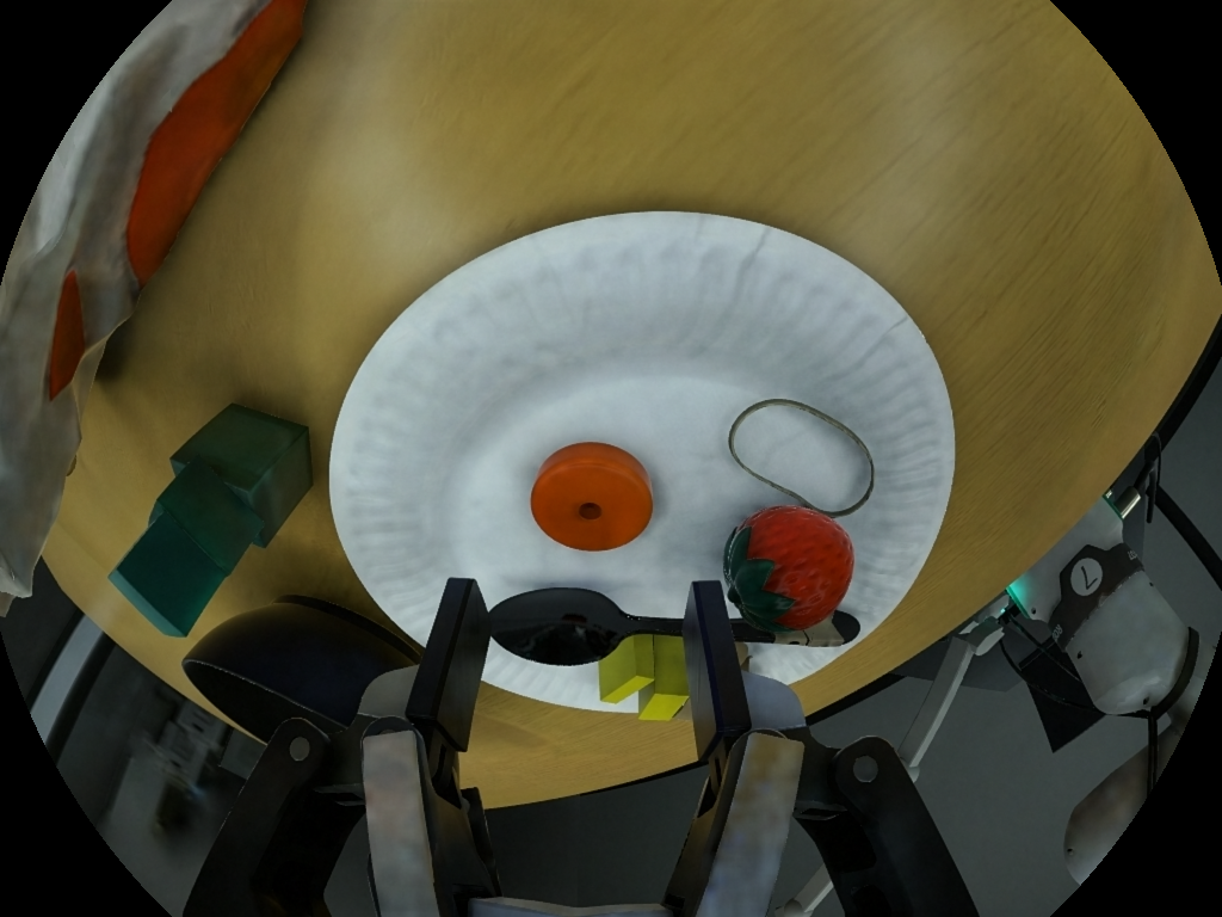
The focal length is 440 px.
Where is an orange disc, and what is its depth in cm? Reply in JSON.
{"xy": [569, 508], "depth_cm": 12.8}
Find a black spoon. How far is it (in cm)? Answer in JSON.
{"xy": [603, 625], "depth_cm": 14.8}
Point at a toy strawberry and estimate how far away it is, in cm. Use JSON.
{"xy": [808, 566], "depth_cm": 11.2}
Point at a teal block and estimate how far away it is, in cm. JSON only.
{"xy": [216, 518], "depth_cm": 8.8}
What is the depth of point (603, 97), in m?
0.077
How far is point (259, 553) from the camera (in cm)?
16.9
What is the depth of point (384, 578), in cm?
14.7
